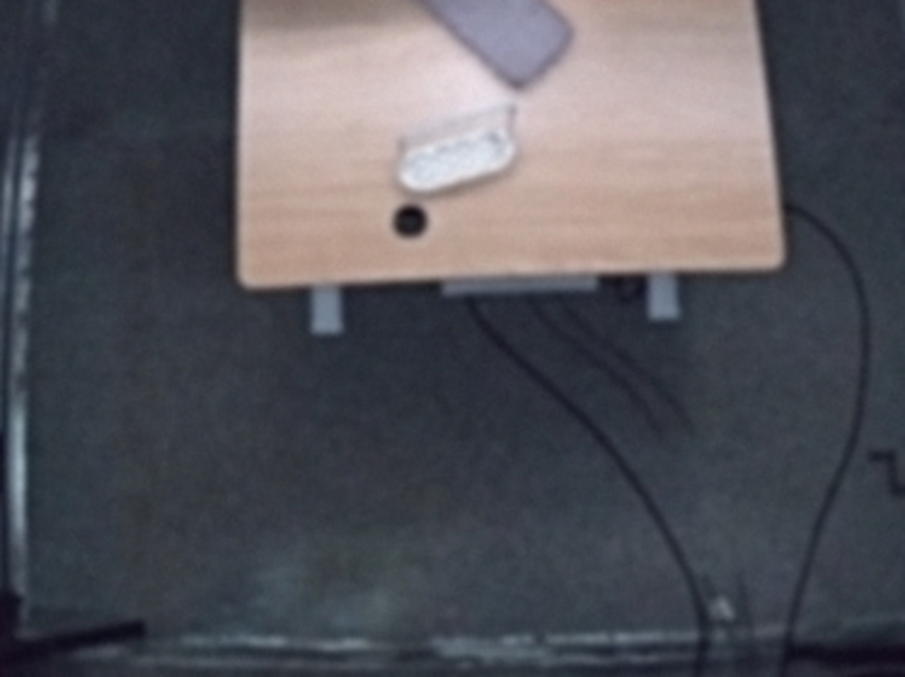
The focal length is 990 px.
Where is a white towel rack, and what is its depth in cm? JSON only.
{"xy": [482, 146], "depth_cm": 138.7}
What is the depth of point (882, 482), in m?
2.027
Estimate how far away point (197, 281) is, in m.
2.023
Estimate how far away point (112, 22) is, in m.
2.052
